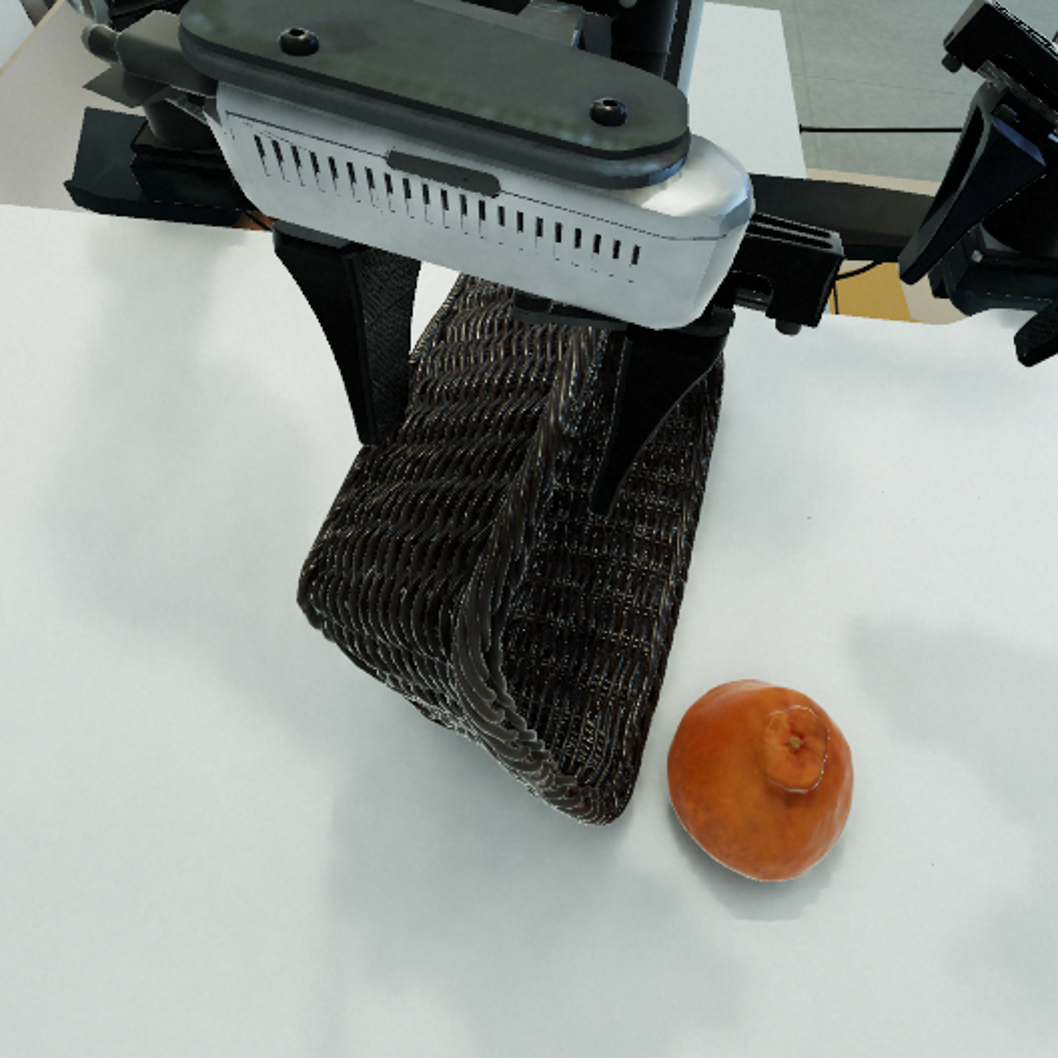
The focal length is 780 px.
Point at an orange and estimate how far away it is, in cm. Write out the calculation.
Position in the image: (730, 768)
Edge pixels: (673, 734), (847, 821)
Span in the image = √((847 − 673)² + (821 − 734)²) = 195 px
Real span ≈ 8.8 cm
Depth = focal length × real span ÷ span in the image = 780 × 8.8 ÷ 195 = 35.2 cm
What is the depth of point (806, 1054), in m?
0.339
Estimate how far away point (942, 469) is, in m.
0.517
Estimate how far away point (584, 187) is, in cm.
11.2
